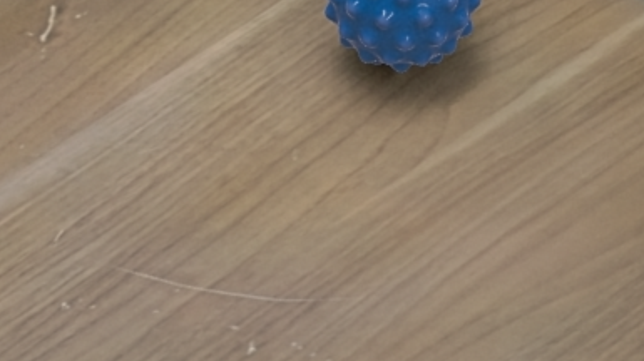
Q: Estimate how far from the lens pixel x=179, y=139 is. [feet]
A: Roughly 4.9 feet from the viewpoint.
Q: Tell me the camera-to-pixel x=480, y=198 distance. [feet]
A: Close to 4.8 feet.
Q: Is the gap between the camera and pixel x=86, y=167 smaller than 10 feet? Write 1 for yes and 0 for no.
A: 1
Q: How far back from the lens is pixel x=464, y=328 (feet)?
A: I'd say 4.6 feet.
